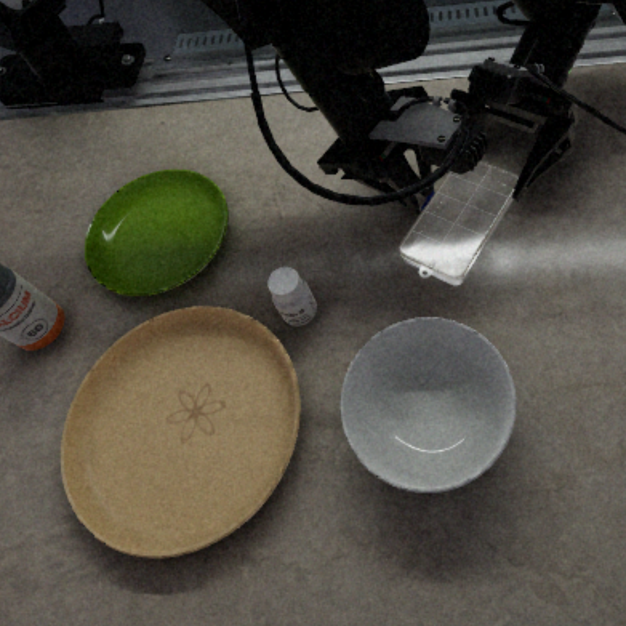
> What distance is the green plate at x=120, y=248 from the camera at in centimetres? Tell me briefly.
The green plate at x=120, y=248 has a depth from the camera of 64.7 centimeters.
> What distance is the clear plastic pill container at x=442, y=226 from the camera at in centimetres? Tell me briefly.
The clear plastic pill container at x=442, y=226 has a depth from the camera of 54.7 centimeters.
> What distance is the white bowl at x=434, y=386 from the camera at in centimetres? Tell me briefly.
The white bowl at x=434, y=386 has a depth from the camera of 50.5 centimeters.
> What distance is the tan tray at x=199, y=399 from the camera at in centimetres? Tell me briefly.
The tan tray at x=199, y=399 has a depth from the camera of 55.4 centimeters.
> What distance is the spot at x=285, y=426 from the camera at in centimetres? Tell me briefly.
The spot at x=285, y=426 has a depth from the camera of 52.3 centimeters.
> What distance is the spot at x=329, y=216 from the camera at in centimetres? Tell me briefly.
The spot at x=329, y=216 has a depth from the camera of 61.0 centimeters.
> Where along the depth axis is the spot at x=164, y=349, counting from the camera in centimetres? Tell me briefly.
The camera is separated from the spot at x=164, y=349 by 58.2 centimeters.
